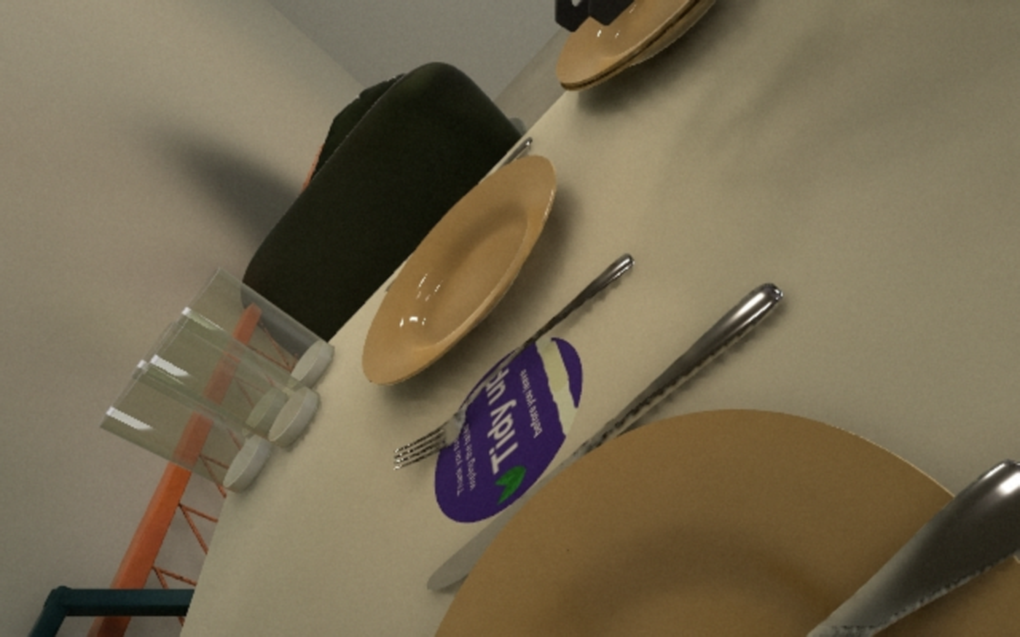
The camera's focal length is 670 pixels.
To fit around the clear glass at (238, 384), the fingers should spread 6.5 cm.
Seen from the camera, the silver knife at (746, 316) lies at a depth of 28.5 cm.
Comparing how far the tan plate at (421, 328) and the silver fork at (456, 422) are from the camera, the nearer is the silver fork.
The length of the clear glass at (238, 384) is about 16.1 cm.
